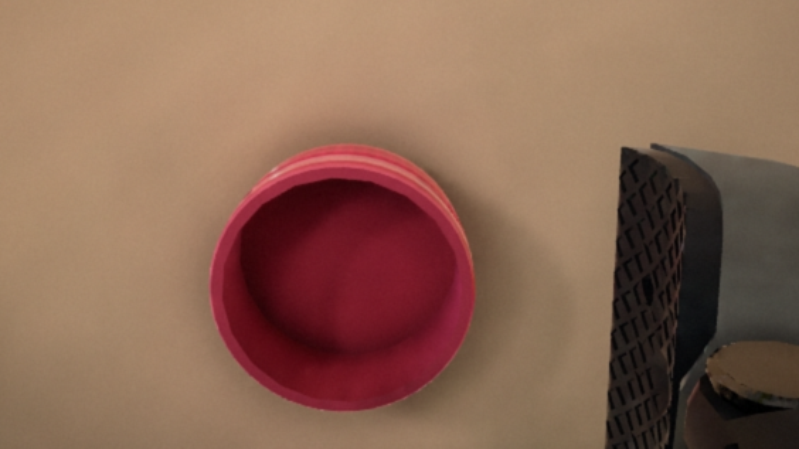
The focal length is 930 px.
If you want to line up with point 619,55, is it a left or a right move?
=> right
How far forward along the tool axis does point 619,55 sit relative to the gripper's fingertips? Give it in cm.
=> 5.2 centimetres
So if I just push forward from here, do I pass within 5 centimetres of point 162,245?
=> yep
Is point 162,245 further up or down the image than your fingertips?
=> up
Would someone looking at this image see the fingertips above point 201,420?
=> yep
